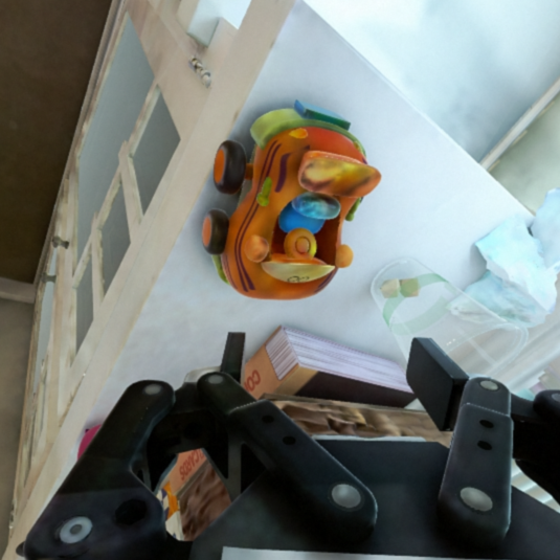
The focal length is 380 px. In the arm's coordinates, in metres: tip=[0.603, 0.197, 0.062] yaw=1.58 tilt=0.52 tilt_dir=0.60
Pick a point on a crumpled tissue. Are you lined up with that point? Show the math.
Crumpled tissue: pixel (558, 230)
Spot straight below the gripper: (270, 247)
Gap right in the picture: about 0.294 m
Gap up in the picture: about -0.059 m (measured parallel to the ground, though from here the point appears above the landing spot)
Picture right, in the arm's axes = (cos(yaw), sin(yaw)) = (cos(1.58), sin(1.58)) = (-0.009, 1.000)
Picture up, in the arm's axes = (-sin(yaw), cos(yaw)) = (-1.000, -0.009)
Move = gap right * picture right + gap up * picture up = 0.294 * (-0.009, 1.000) + (-0.059) * (-1.000, -0.009) = (0.056, 0.295) m
Goal = tip + move = (0.603, 0.197) + (0.056, 0.295) = (0.659, 0.492) m
Length of the move = sqrt(0.056^2 + 0.295^2) = 0.300 m
Lined up (within 0.02 m)? 0.300 >= 0.02, so no
